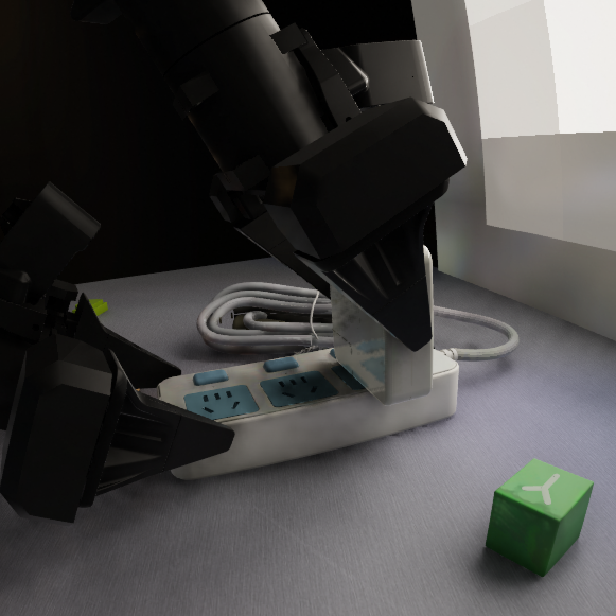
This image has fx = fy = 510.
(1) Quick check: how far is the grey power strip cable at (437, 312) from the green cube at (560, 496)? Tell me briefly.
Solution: Around 230 millimeters, point to point.
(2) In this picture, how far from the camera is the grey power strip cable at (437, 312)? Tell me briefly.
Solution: 382 millimeters or so.
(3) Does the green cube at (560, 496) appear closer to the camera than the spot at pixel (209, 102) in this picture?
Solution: Yes
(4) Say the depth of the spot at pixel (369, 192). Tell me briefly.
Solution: Close to 145 millimeters.
